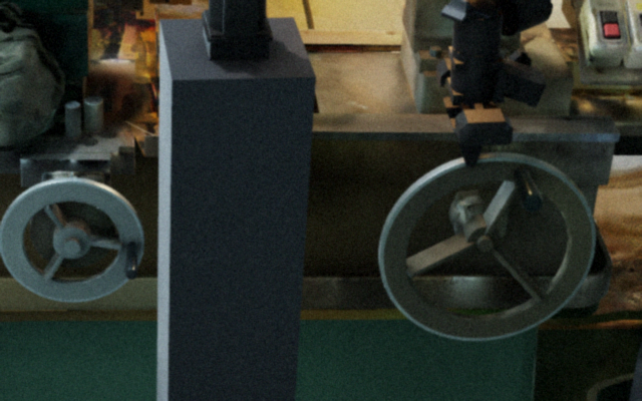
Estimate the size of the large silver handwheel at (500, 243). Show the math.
Actual span ~ 27.7 cm
Endpoints: (379, 268), (594, 225)
Span in pixels = sqrt((594 - 379)**2 + (268 - 225)**2) = 219 px
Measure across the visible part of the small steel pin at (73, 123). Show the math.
Actual span ~ 4.5 cm
Endpoints: (73, 101), (73, 138)
Span in pixels = 138 - 101 = 37 px
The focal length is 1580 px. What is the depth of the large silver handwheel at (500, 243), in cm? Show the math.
Distance = focal length * actual span / span in pixels = 1580 * 27.7 / 219 = 199.8 cm
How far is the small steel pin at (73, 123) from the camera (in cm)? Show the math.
Distance = focal length * actual span / span in pixels = 1580 * 4.5 / 37 = 192.2 cm
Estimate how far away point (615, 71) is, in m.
2.056
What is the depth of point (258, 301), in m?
1.665
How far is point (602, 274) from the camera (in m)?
2.128
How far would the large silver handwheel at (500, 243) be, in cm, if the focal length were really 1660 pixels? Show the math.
Distance = focal length * actual span / span in pixels = 1660 * 27.7 / 219 = 210.0 cm
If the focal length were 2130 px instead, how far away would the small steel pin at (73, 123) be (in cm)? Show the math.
Distance = focal length * actual span / span in pixels = 2130 * 4.5 / 37 = 259.1 cm
